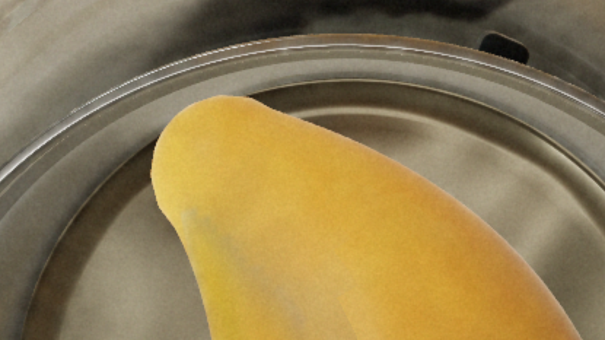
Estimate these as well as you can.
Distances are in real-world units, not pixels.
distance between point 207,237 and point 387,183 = 0.013 m.
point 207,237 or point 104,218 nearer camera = Point 207,237.
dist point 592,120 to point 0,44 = 0.078 m.
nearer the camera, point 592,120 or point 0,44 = Point 592,120.
